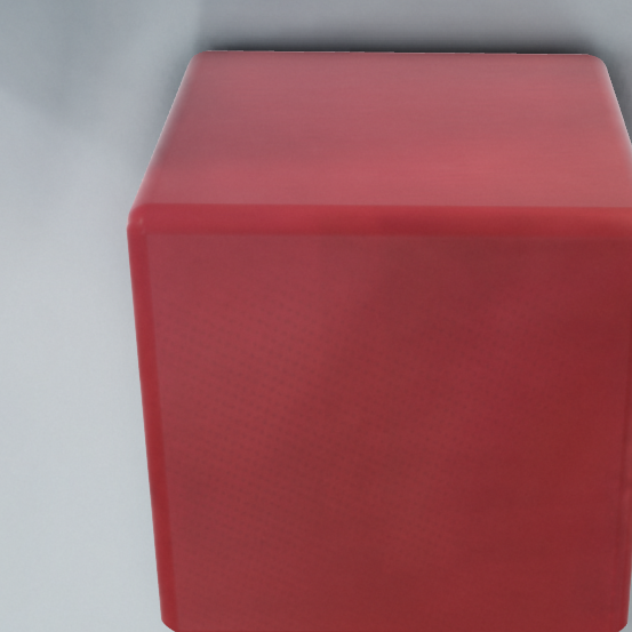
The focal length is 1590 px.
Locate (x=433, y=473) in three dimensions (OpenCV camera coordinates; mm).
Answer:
(12, 16, 157)

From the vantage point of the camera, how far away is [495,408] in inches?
6.03

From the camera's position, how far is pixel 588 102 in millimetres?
171

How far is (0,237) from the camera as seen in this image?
203 mm

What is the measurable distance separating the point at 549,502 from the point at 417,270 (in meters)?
0.03

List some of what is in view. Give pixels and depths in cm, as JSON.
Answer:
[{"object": "red cube", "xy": [367, 429], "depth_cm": 15.5}]

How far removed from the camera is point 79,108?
0.20 metres

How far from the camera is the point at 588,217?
145 millimetres

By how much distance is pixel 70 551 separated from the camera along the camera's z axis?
0.734 feet

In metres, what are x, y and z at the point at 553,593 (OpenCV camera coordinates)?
(0.025, 0.029, 0.162)

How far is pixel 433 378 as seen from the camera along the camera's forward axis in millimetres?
152

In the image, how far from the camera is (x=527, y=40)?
18.8cm
